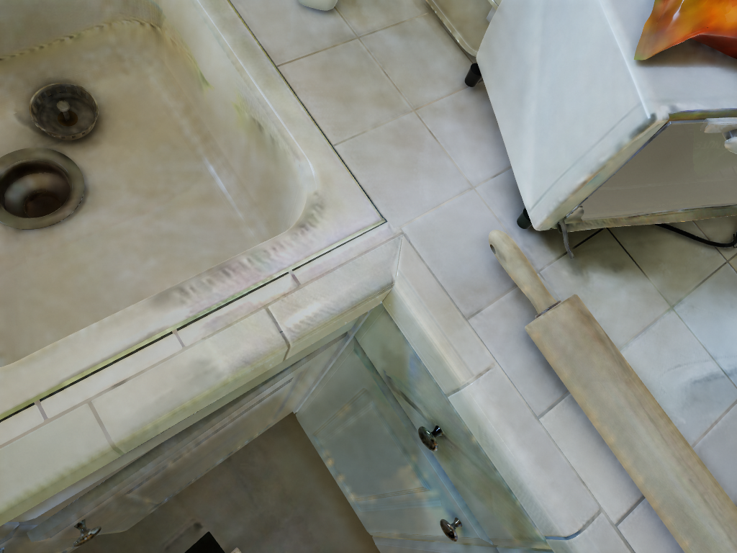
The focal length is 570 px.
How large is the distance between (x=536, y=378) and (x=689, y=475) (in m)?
0.145

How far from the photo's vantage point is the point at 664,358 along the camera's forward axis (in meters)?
0.590

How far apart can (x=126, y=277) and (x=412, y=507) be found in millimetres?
530

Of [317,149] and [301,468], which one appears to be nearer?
[317,149]

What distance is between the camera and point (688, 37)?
438 mm

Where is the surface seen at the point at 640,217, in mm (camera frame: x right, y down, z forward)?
(287, -63, 606)

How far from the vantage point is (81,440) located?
17.06 inches

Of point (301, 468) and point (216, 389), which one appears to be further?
point (301, 468)

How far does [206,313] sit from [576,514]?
36.7 cm

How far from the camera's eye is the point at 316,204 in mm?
559

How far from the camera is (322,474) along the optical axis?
134.1cm

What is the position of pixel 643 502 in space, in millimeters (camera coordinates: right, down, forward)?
(251, 206, 523)

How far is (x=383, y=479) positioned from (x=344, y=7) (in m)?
0.692

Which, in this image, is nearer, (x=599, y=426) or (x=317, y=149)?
(x=599, y=426)

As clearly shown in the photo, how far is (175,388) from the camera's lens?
1.523 ft

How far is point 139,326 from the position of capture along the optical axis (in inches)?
18.56

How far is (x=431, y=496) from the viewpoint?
0.784 metres
